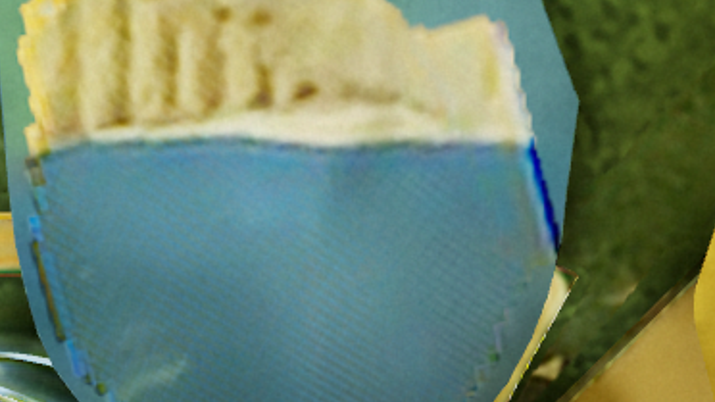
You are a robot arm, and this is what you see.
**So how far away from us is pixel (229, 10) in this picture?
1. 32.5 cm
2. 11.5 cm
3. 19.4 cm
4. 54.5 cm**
2

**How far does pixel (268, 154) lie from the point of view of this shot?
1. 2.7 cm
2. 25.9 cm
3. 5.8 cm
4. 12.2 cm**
4

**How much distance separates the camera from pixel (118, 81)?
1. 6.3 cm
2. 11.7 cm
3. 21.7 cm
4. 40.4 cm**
2

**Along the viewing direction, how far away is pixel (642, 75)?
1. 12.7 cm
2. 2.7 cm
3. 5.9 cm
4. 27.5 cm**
1

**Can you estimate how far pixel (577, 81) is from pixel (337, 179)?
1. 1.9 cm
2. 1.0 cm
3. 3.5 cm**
3

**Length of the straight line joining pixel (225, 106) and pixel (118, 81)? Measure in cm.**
1.4 cm

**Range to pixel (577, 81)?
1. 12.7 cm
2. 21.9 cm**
1

